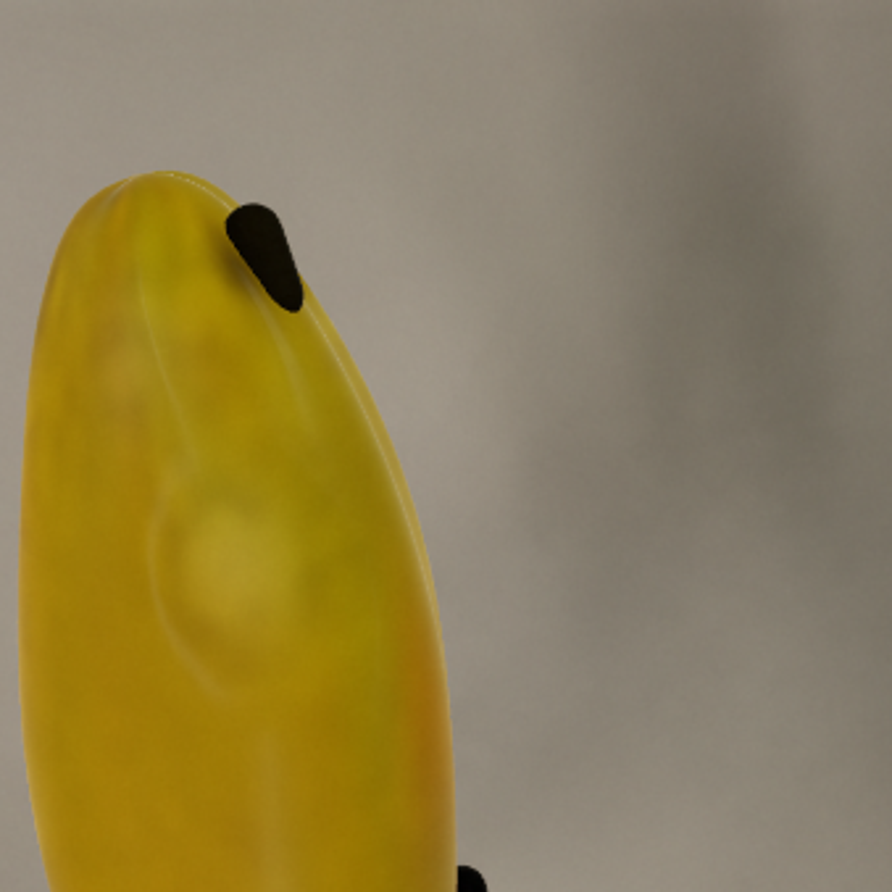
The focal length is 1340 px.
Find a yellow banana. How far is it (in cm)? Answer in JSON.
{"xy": [282, 614], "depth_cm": 8.3}
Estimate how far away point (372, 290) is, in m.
0.27
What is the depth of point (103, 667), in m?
0.09
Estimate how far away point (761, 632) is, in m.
0.32
